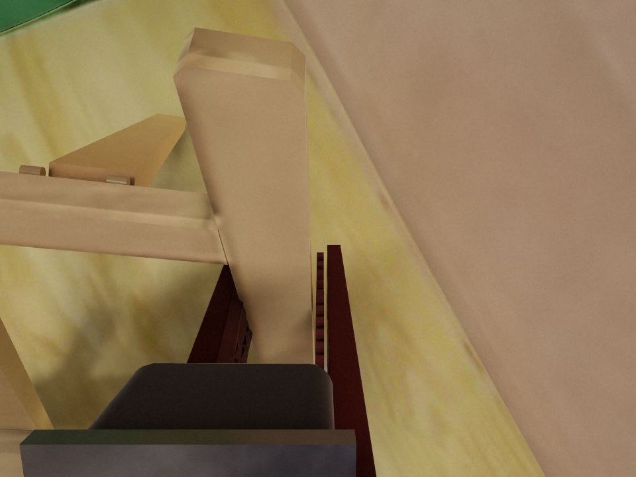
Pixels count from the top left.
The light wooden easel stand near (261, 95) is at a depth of 6.6 cm.
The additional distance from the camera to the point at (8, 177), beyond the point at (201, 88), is 2.7 cm.
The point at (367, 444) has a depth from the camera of 8.4 cm.
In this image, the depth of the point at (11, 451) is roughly 21.8 cm.
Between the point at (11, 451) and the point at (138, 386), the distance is 22.6 cm.
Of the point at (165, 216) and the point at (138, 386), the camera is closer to the point at (138, 386).
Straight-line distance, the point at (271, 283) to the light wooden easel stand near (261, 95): 5.3 cm.
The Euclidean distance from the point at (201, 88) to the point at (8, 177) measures 5.4 cm.
